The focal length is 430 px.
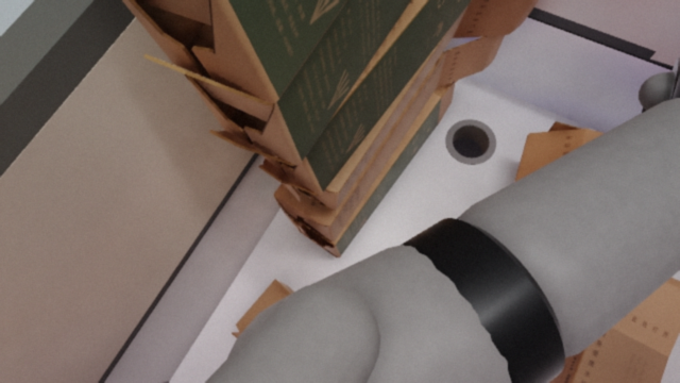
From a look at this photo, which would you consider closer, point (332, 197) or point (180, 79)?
point (180, 79)

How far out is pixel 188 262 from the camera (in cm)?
37.2

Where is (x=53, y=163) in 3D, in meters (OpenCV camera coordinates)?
(-0.137, -0.014, 0.205)

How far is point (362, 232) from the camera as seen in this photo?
1.618 feet

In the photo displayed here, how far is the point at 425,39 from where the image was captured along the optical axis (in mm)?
307

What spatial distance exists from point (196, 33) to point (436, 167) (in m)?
0.363

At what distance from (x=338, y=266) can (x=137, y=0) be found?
36.2cm

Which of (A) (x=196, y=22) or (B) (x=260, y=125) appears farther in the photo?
(B) (x=260, y=125)

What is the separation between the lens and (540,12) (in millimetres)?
406

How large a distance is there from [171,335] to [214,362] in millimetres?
73

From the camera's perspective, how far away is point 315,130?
0.232 metres

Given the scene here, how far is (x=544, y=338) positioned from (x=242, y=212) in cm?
33.8

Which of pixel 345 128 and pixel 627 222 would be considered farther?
pixel 345 128

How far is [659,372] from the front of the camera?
366 millimetres

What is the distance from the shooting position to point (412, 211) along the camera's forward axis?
0.496 m

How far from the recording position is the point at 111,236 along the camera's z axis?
10.48 inches

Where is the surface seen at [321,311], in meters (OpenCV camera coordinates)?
(-0.005, 0.030, 0.109)

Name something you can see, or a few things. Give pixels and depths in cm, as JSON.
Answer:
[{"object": "stacked carton", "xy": [476, 26], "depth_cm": 39.4}]
